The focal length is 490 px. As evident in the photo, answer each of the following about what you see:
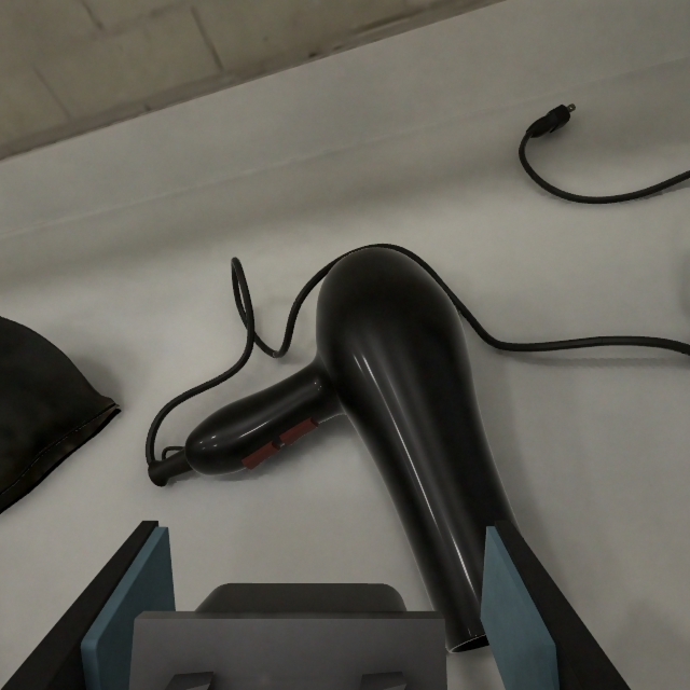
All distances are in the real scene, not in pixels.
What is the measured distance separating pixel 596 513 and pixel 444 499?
3.32 inches

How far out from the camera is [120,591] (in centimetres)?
10.4

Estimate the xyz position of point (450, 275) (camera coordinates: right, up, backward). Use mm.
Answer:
(81, 53, -377)

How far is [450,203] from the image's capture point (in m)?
0.442

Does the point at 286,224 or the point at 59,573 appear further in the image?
the point at 286,224

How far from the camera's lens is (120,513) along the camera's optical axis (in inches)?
12.44

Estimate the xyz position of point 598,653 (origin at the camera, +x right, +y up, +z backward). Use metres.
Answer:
(0.045, -0.055, -0.087)

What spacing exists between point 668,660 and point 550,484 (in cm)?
8.0

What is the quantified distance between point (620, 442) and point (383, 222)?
0.918 ft

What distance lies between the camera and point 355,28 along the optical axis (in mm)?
510

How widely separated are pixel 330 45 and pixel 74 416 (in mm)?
445

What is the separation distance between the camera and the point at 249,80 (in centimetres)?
55.2

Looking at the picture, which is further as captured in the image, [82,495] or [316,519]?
[82,495]

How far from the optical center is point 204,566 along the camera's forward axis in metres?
0.274

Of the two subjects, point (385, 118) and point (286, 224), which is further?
point (385, 118)

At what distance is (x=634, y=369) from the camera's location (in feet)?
0.909

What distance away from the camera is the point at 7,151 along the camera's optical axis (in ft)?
2.137
